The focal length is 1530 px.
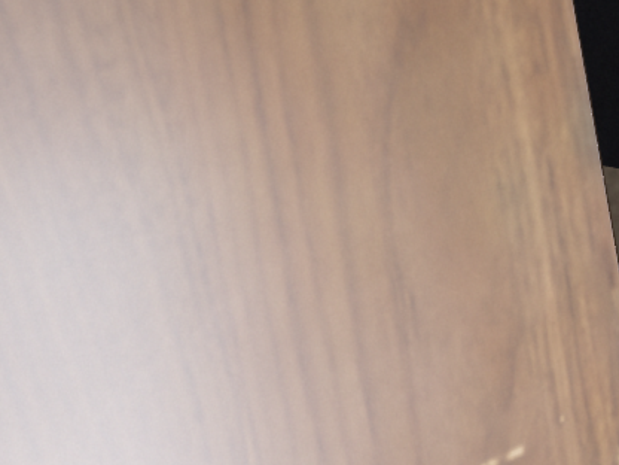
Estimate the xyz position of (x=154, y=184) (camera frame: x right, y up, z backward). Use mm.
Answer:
(-37, 11, -361)

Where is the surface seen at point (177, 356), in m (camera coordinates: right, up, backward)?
(-0.032, -0.030, -0.369)

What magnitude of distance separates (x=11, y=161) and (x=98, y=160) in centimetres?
2.1

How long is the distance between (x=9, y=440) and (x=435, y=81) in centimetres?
13.6

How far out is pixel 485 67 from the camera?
15.30 inches

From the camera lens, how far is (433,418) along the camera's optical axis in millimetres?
397

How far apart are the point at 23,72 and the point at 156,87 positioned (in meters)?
0.03

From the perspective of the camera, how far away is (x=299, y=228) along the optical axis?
1.234ft

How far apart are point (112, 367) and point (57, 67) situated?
0.238ft

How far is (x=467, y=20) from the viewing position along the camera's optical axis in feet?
1.26

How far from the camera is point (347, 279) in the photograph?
38.3 centimetres

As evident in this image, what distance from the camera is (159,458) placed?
0.37m

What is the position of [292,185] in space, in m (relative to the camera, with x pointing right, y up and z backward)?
(-0.004, 0.011, -0.374)

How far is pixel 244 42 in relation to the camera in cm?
36.4

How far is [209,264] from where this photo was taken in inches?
14.52

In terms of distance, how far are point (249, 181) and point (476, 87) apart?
64mm

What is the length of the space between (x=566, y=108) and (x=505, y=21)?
0.093 ft

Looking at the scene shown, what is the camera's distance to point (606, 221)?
1.337 ft
